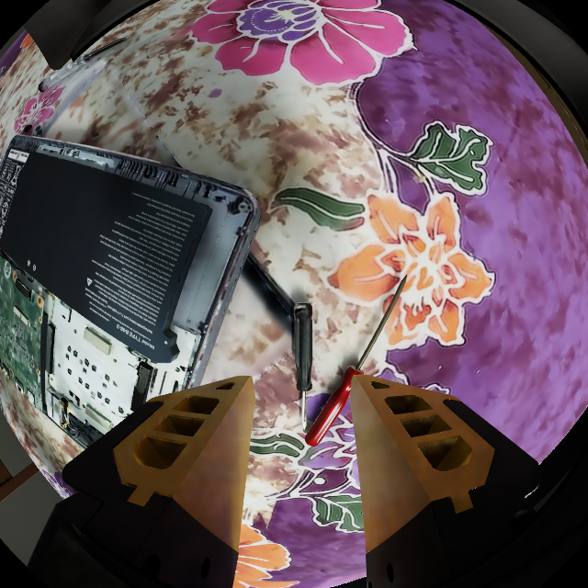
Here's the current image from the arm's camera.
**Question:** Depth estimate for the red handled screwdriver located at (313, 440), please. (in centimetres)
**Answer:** Looking through the camera, the red handled screwdriver located at (313, 440) is about 14.3 centimetres away.

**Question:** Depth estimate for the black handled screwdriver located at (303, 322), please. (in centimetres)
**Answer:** Looking through the camera, the black handled screwdriver located at (303, 322) is about 13.9 centimetres away.

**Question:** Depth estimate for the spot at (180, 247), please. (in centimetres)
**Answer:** Looking through the camera, the spot at (180, 247) is about 11.8 centimetres away.

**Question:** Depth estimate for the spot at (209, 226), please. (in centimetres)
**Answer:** Looking through the camera, the spot at (209, 226) is about 12.6 centimetres away.

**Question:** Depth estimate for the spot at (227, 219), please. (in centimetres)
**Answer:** Looking through the camera, the spot at (227, 219) is about 12.5 centimetres away.

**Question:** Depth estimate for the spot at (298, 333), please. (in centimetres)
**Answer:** Looking through the camera, the spot at (298, 333) is about 14.0 centimetres away.

